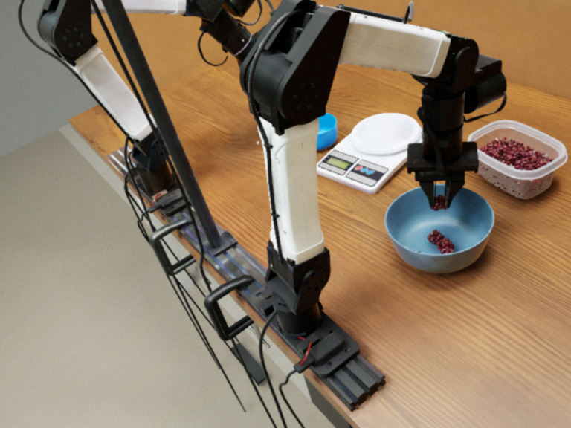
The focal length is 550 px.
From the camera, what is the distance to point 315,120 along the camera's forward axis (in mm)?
616

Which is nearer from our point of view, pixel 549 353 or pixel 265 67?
pixel 265 67

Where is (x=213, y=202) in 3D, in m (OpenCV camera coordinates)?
(-0.148, -0.024, 1.136)

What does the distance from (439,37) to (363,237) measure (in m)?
0.399

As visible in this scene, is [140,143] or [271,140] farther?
[140,143]

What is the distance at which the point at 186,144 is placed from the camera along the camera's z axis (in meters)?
1.335

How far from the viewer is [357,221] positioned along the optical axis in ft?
3.294

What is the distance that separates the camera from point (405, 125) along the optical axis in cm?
113.5

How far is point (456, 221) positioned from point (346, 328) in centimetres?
27.8

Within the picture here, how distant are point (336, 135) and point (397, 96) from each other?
0.726ft

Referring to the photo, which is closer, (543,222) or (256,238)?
(543,222)

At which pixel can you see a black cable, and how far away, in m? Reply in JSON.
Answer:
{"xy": [207, 283], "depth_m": 1.013}

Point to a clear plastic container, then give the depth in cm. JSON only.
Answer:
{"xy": [508, 129], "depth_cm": 101.8}

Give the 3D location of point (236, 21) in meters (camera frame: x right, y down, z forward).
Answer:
(-0.098, -0.379, 1.085)

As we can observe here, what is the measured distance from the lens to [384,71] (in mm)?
1408

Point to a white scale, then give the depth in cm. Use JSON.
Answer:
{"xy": [382, 137], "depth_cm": 112.2}

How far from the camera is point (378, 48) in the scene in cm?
62.9

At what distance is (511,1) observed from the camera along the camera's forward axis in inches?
45.34

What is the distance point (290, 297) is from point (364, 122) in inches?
21.44

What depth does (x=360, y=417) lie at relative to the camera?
2.352 feet
